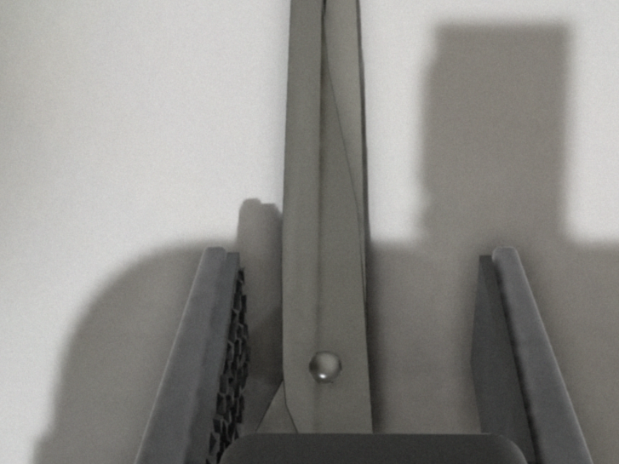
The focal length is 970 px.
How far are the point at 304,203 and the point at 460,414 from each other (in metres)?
0.05

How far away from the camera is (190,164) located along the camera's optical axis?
19.1 centimetres

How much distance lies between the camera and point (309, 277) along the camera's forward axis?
17.9 cm

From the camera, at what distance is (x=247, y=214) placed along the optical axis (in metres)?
0.19

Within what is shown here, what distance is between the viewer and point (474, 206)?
0.614 ft

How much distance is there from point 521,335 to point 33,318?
94 mm

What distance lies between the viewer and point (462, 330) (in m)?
0.18

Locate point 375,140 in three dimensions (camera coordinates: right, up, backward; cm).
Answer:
(1.3, 1.8, -19.0)

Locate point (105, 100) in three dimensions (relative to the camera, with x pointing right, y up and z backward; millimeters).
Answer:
(-41, 26, -194)

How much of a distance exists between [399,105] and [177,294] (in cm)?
5.7

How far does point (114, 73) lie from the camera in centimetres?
19.5

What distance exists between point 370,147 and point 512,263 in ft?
0.14

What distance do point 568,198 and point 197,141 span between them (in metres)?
0.07

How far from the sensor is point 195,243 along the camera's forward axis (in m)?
0.19

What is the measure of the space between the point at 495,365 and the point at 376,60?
0.07 m

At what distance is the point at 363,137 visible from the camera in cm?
19.1

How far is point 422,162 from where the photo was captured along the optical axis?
7.45 inches

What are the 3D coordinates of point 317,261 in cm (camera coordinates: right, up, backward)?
(0.1, -0.6, -18.0)
